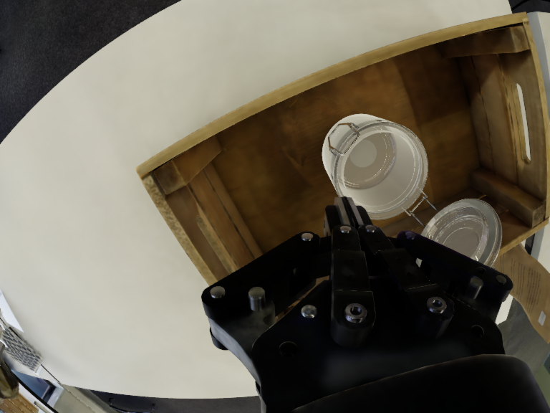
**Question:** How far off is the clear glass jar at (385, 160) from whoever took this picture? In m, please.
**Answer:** 0.304 meters

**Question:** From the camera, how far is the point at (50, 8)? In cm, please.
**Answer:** 76.0 centimeters

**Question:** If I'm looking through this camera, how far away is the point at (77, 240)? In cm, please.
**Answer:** 38.6 centimeters

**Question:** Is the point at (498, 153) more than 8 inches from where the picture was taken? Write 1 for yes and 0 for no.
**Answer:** 1

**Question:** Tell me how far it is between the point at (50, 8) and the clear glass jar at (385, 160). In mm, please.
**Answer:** 1606 millimeters

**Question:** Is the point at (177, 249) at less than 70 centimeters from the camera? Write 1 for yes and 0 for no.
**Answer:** 1

